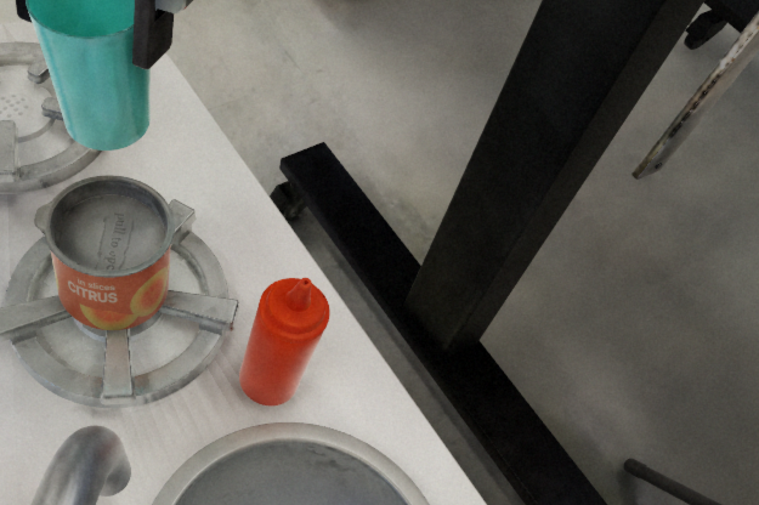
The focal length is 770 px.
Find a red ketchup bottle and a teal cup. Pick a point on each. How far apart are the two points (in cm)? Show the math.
Red ketchup bottle: pixel (277, 373), depth ≈ 40.2 cm
Teal cup: pixel (74, 45), depth ≈ 29.1 cm
Offset across the image ≈ 15.4 cm
Depth offset = 40.2 - 29.1 = 11.1 cm
Straight-line distance = √(offset across the image² + depth offset²) = √(15.4² + 11.1²) = 19.0 cm
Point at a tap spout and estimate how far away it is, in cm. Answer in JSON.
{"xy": [74, 503], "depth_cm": 24.3}
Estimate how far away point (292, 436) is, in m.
0.431
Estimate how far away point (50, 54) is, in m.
0.302
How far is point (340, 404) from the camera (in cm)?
44.7
